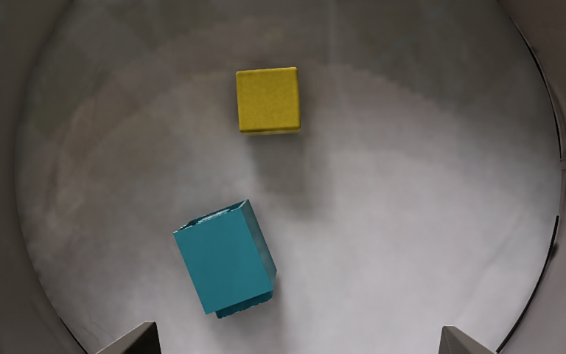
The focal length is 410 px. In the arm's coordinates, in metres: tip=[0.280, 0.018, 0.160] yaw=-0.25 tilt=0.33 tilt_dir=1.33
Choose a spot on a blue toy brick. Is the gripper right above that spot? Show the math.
Blue toy brick: pixel (208, 247)
Spot straight below the gripper: (299, 255)
Offset right in the image ~ -0.039 m
Offset up in the image ~ 0.010 m
Image right, in the arm's axes = (cos(yaw), sin(yaw)) = (cos(-0.25), sin(-0.25)) = (0.969, -0.247)
Image up, in the arm's axes = (-sin(yaw), cos(yaw)) = (0.247, 0.969)
Move = offset right * image right + offset up * image up = -0.039 * (0.969, -0.247) + 0.010 * (0.247, 0.969) = (-0.035, 0.019) m
New position = tip + move = (0.280, 0.018) + (-0.035, 0.019) = (0.245, 0.037) m
Distance to move = sqrt((-0.035)**2 + 0.019**2) = 0.040 m
Lined up (within 0.02 m)? 0.040 >= 0.02, so no
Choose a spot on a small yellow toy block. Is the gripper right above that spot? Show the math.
Small yellow toy block: pixel (264, 94)
Spot straight below the gripper: (299, 255)
Offset right in the image ~ -0.014 m
Offset up in the image ~ 0.077 m
Image right, in the arm's axes = (cos(yaw), sin(yaw)) = (cos(-0.25), sin(-0.25)) = (0.969, -0.247)
Image up, in the arm's axes = (-sin(yaw), cos(yaw)) = (0.247, 0.969)
Move = offset right * image right + offset up * image up = -0.014 * (0.969, -0.247) + 0.077 * (0.247, 0.969) = (0.005, 0.078) m
New position = tip + move = (0.280, 0.018) + (0.005, 0.078) = (0.285, 0.096) m
Distance to move = sqrt(0.005**2 + 0.078**2) = 0.078 m
Lined up (within 0.02 m)? 0.078 >= 0.02, so no
